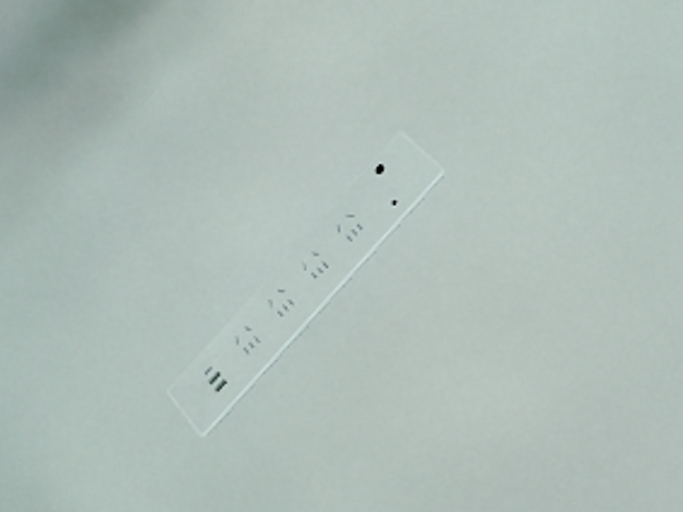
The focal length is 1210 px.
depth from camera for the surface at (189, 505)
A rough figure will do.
Roughly 97 cm

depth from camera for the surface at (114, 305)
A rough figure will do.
Roughly 106 cm

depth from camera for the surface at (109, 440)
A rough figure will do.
Roughly 102 cm

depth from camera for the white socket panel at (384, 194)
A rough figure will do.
Roughly 97 cm

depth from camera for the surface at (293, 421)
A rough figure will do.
Roughly 95 cm

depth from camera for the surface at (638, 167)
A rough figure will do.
Roughly 88 cm

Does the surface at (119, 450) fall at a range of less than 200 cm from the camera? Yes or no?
Yes

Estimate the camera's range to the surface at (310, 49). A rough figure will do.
Roughly 105 cm

